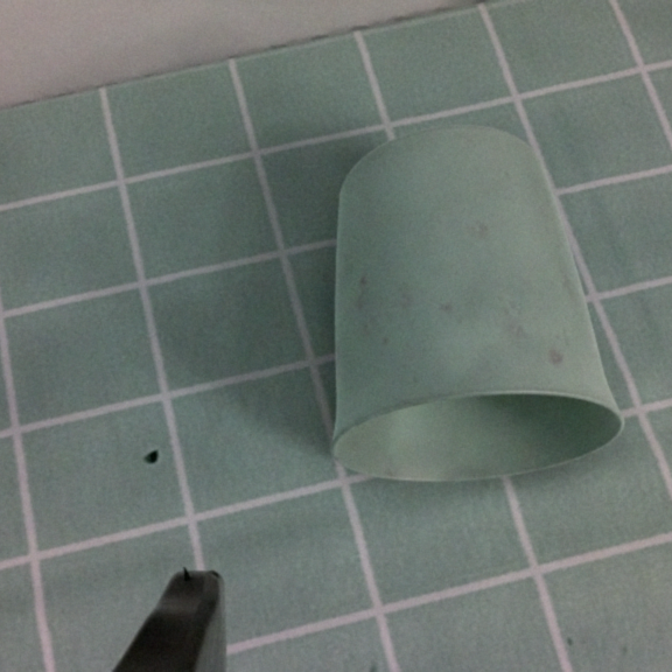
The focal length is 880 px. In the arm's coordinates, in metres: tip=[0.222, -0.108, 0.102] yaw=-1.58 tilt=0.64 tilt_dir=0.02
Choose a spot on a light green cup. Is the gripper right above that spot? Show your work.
Light green cup: pixel (420, 371)
Spot straight below the gripper: (431, 630)
Gap right in the image ≈ -0.008 m
Gap up in the image ≈ 0.057 m
Image right, in the arm's axes = (cos(yaw), sin(yaw)) = (cos(-1.58), sin(-1.58)) = (-0.009, -1.000)
Image up, in the arm's axes = (-sin(yaw), cos(yaw)) = (1.000, -0.009)
Move = gap right × image right + gap up × image up = -0.008 × (-0.009, -1.000) + 0.057 × (1.000, -0.009) = (0.057, 0.007) m
Target = tip + move = (0.222, -0.108) + (0.057, 0.007) = (0.279, -0.101) m
Distance to move = √(0.057² + 0.007²) = 0.057 m
Lined up (within 0.02 m)? 0.057 ≥ 0.02, so no
